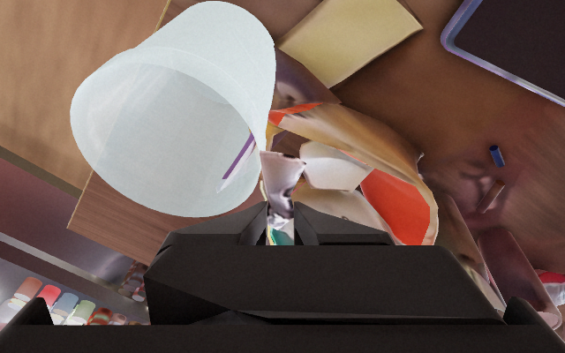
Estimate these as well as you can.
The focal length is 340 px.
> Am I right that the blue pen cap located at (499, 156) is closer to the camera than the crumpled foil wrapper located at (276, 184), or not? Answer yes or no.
No.
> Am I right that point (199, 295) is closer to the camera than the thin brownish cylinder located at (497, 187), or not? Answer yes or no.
Yes.
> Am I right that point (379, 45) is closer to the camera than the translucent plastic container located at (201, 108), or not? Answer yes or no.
Yes.
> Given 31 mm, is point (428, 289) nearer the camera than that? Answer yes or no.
No.
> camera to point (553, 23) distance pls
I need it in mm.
Roughly 249 mm.
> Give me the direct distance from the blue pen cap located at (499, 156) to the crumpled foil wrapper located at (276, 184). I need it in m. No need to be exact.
approx 0.30 m
